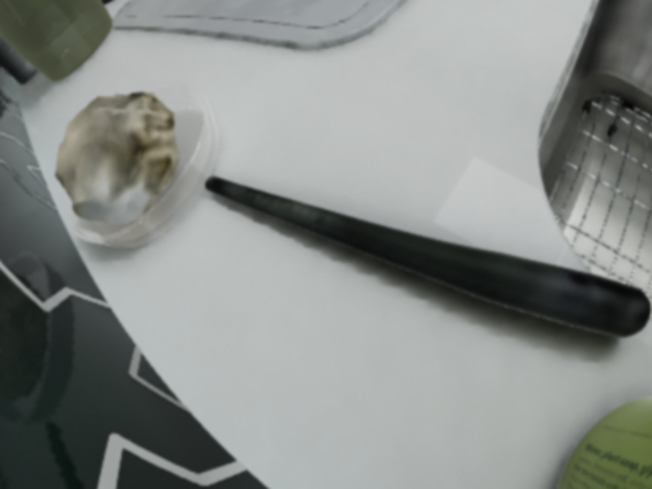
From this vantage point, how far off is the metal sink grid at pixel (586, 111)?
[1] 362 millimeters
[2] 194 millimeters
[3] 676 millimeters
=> 1
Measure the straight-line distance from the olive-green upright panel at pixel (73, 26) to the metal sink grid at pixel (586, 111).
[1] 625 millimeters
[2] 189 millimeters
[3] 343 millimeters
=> 1
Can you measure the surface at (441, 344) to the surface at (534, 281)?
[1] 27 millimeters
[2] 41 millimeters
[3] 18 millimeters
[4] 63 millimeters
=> 2
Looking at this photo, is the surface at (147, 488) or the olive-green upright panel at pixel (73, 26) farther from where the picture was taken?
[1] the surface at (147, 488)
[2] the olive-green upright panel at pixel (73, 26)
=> 2
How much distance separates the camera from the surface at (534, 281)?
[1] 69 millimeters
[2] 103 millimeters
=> 2
